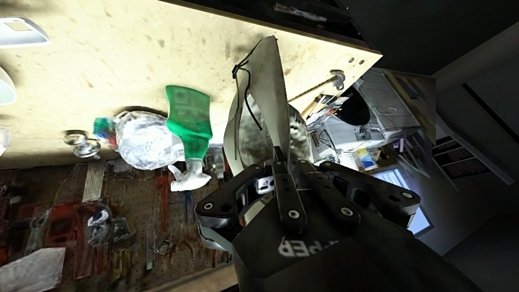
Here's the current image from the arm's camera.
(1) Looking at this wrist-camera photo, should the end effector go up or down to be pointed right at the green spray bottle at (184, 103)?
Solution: up
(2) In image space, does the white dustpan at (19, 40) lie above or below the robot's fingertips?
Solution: above
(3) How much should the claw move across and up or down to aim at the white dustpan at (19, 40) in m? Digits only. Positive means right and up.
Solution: -0.343, +0.128
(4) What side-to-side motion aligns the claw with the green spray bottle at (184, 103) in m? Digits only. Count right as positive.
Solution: -0.200
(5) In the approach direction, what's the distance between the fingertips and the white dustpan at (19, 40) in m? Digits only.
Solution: 0.104
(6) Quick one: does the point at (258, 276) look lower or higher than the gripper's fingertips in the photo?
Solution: lower
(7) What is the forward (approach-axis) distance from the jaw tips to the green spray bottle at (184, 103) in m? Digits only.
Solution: 0.245
